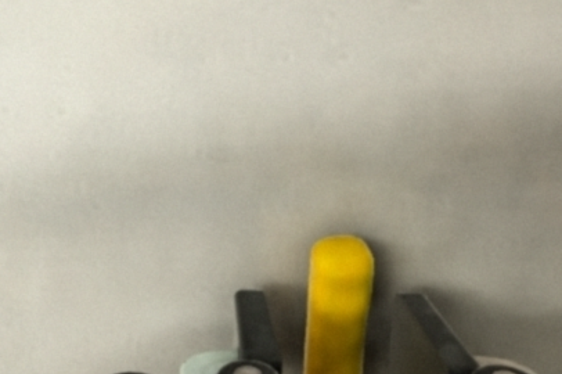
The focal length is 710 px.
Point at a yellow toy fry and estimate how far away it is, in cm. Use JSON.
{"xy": [331, 340], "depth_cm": 16.6}
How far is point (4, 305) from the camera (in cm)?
18.1
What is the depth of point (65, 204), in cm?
17.4
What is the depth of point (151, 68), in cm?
16.5
